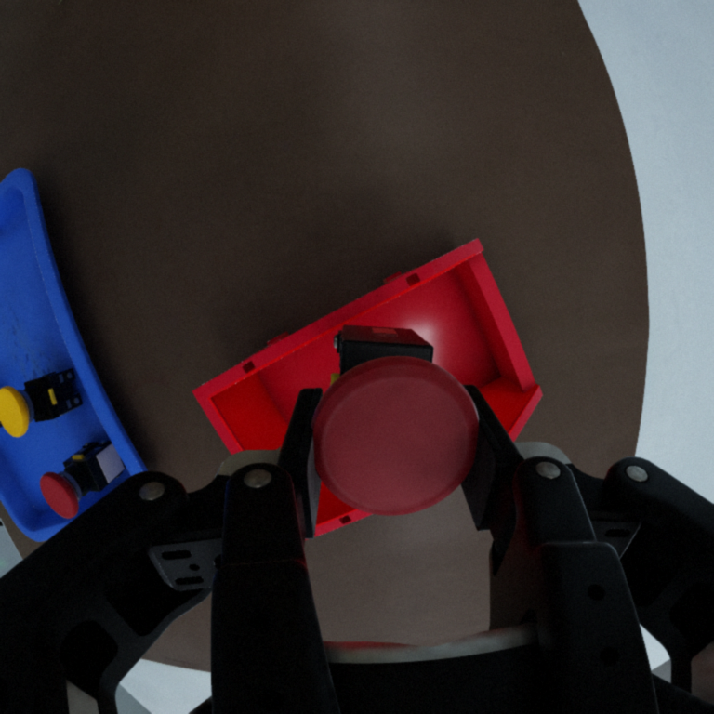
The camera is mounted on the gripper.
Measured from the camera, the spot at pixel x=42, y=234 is 19.8 centimetres away.
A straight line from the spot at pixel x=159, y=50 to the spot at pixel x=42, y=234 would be 18.7 centimetres long.
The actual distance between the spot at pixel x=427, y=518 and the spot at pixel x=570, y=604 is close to 27.8 centimetres.
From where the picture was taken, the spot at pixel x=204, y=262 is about 24.0 centimetres away.
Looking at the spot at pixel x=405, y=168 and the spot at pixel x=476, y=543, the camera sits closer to the spot at pixel x=405, y=168.
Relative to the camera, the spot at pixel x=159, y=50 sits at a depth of 20.0 centimetres.
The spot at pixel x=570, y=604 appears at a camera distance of 2.9 centimetres.
